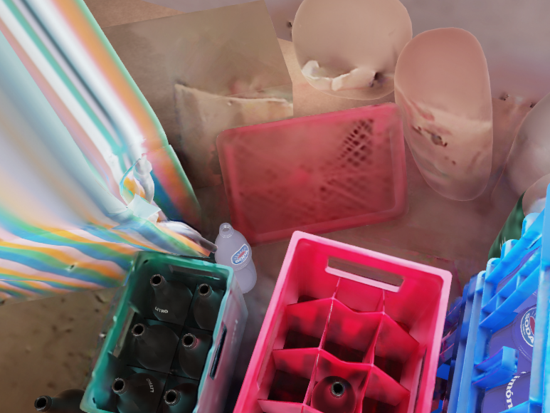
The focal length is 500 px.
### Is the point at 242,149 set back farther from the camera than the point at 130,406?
yes

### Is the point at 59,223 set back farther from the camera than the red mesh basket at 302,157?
no

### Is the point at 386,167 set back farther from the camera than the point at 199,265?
yes

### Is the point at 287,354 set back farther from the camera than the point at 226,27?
no

